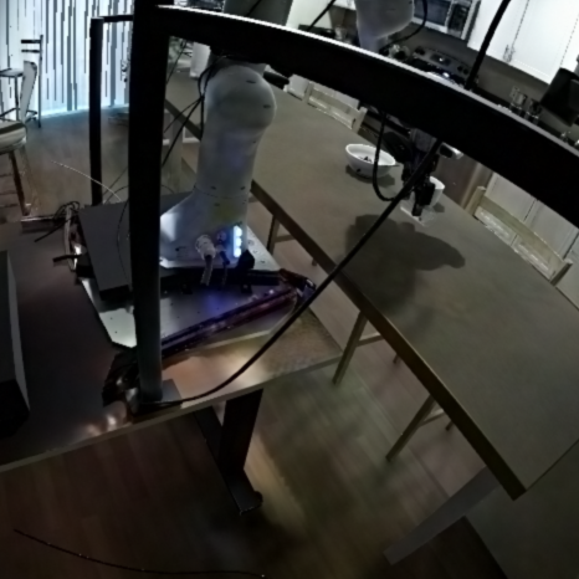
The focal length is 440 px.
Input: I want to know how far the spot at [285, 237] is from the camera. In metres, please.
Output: about 2.22 meters
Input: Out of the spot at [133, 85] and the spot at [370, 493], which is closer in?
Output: the spot at [133, 85]
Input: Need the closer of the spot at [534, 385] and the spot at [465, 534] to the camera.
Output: the spot at [534, 385]
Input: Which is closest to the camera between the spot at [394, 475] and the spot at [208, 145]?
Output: the spot at [208, 145]
